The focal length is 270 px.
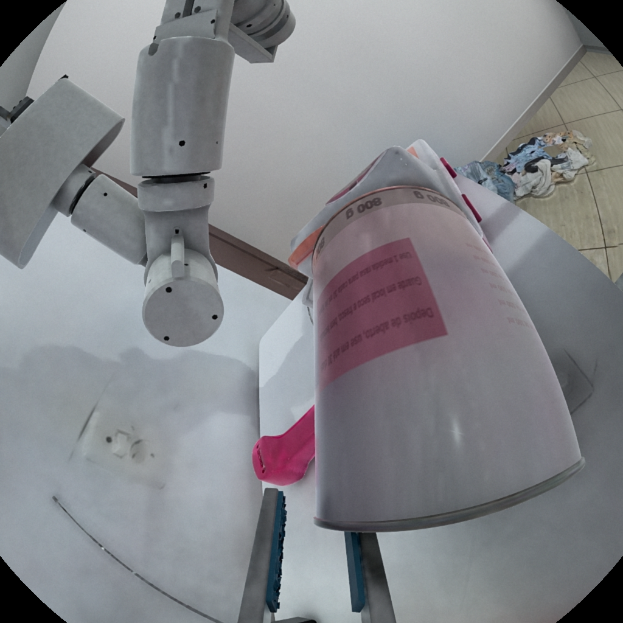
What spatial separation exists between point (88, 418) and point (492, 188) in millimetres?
1529

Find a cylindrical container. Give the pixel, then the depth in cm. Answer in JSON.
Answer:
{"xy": [440, 411], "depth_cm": 7.0}

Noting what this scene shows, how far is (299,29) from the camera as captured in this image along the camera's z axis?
2.508 ft

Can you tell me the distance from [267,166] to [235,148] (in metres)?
0.193

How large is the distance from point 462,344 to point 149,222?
211mm

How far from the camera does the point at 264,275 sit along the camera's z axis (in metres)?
1.419

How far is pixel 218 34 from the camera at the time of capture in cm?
10.4

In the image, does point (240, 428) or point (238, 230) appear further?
point (238, 230)

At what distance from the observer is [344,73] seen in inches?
37.03

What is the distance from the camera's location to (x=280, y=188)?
4.330ft

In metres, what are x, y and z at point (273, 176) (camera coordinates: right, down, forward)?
(-0.194, -0.689, 1.271)

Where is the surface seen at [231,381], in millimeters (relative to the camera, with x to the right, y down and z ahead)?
(-135, 118, 438)

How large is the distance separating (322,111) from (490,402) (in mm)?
1409

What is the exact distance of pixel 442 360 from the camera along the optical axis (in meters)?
0.079

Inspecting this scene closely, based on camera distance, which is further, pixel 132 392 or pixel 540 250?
pixel 132 392

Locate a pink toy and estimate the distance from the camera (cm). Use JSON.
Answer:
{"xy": [277, 464], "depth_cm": 25.8}

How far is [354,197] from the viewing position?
180 mm

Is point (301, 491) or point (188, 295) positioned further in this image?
point (301, 491)

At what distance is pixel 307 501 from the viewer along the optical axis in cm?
25.0
